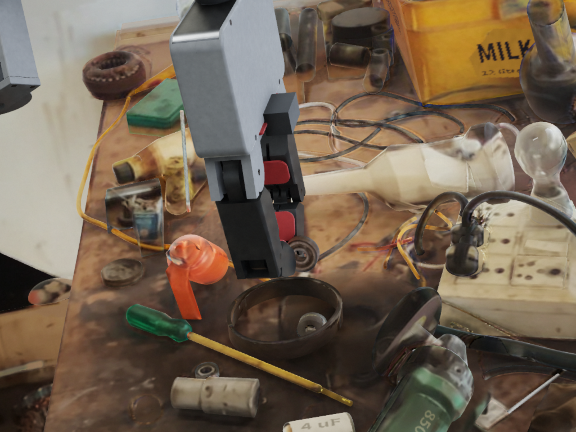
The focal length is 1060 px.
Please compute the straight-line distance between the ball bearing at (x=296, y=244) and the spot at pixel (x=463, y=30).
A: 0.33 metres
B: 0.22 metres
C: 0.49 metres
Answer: C
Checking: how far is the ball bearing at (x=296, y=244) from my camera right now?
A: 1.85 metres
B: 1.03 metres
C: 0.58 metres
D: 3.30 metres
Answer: B
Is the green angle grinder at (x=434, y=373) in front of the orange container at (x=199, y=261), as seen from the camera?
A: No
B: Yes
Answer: B
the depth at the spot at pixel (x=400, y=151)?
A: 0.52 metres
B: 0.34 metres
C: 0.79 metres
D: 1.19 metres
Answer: D
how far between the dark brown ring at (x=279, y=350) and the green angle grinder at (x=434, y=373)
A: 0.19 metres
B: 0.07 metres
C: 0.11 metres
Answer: A
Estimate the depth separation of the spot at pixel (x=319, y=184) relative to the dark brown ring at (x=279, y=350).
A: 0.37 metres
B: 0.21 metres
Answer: B
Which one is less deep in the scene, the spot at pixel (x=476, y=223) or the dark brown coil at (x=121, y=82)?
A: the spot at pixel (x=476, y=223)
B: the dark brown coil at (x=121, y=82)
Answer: A
